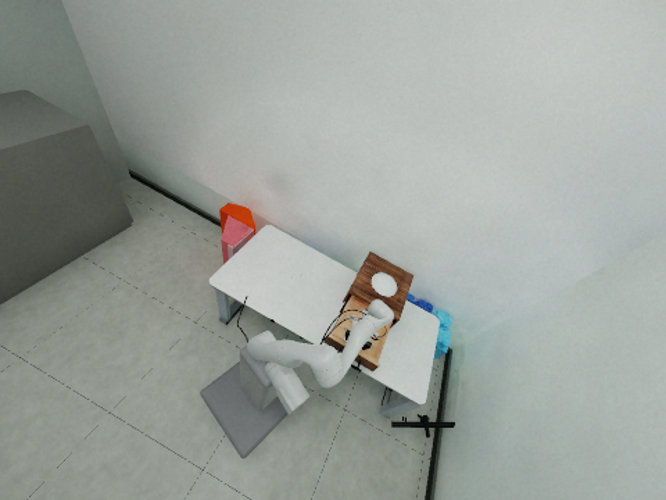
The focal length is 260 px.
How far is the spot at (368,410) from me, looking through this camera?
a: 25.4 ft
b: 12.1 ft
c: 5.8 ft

c

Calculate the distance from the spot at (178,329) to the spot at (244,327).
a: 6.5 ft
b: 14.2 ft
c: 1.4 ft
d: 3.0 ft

c

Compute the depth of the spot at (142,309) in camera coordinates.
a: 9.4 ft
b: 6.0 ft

b

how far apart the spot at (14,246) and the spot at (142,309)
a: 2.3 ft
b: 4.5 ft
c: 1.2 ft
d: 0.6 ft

a

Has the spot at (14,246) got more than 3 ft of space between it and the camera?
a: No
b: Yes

b

